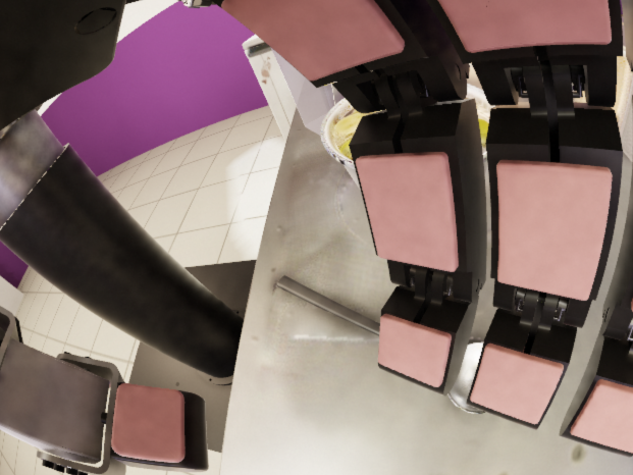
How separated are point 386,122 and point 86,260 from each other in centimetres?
38.6

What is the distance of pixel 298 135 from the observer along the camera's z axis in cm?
33.8

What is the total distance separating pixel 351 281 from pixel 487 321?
93 millimetres

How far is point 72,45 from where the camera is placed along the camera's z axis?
2.1 cm

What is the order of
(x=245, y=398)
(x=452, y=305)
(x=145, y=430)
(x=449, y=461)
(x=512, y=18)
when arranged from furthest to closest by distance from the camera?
(x=245, y=398) > (x=449, y=461) > (x=452, y=305) > (x=145, y=430) > (x=512, y=18)

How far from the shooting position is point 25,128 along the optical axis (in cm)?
19.6

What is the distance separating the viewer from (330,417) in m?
0.140

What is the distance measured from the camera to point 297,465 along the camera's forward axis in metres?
0.126

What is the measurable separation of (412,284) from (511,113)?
58 millimetres

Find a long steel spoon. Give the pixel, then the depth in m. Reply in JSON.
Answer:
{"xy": [350, 317], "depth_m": 0.168}

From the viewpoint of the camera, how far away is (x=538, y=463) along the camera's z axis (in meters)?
0.085

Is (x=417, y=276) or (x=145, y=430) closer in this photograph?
(x=145, y=430)

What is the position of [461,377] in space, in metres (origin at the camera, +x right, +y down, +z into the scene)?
(0.077, 0.075, 0.129)

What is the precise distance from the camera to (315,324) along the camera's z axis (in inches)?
7.10

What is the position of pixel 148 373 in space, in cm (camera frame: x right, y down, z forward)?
(-48.4, 39.3, 67.3)

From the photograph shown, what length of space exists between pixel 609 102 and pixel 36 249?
0.444 meters

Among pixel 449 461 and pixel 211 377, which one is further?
pixel 211 377

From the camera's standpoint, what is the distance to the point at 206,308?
0.501 metres
